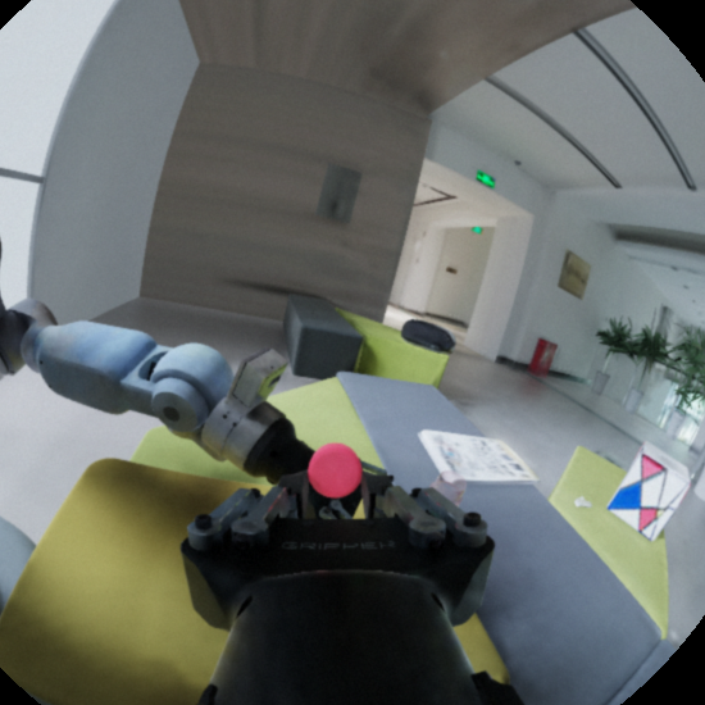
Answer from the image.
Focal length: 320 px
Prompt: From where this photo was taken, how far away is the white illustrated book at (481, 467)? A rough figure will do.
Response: 0.79 m

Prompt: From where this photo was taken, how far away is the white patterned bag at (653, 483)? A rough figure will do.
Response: 0.56 m

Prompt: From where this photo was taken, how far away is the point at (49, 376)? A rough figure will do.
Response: 0.26 m

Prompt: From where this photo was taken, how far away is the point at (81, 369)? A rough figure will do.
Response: 0.25 m

